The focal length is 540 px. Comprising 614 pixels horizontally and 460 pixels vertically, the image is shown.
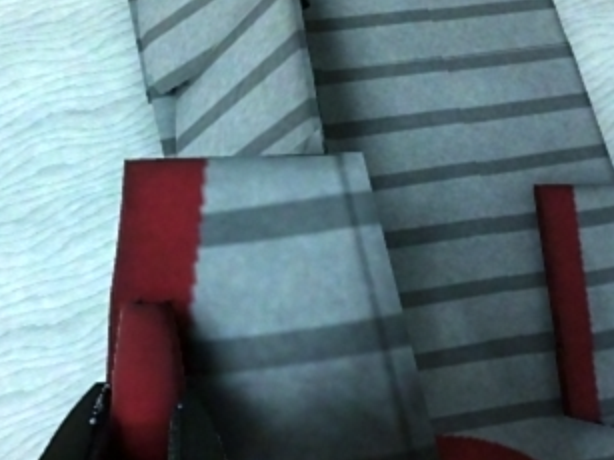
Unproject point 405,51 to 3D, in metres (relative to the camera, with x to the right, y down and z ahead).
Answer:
(0.044, -0.086, 0.272)

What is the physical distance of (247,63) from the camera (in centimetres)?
18.6

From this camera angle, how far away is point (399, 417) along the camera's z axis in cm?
11.6

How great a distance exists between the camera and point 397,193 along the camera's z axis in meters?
0.26

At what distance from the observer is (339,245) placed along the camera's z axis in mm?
119

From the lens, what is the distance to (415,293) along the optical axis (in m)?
0.25

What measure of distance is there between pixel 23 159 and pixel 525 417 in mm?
236

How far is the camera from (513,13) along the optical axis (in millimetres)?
297

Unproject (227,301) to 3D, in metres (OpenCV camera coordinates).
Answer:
(-0.017, 0.014, 0.111)

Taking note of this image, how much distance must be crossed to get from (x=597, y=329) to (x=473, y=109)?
0.11 m

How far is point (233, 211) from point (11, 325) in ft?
0.44

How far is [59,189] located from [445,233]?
169 mm

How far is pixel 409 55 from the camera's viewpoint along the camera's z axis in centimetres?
27.3

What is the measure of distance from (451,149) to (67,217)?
176 mm

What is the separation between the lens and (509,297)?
0.27 metres

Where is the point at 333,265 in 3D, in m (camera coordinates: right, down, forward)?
(0.004, 0.007, 0.118)

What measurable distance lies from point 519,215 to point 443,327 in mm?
65

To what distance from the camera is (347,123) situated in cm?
25.4
